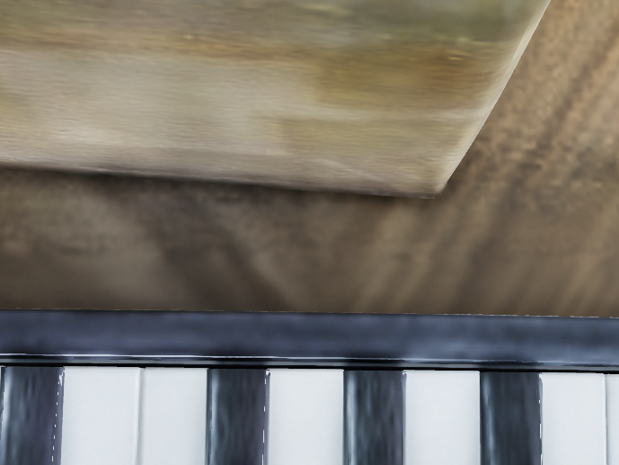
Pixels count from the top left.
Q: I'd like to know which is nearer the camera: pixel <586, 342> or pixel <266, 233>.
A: Pixel <586, 342>
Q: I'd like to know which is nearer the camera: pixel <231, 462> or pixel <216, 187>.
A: Pixel <231, 462>
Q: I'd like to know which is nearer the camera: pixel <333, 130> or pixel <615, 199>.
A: Pixel <333, 130>
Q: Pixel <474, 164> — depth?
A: About 0.221 m
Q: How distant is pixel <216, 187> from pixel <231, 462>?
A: About 0.070 m
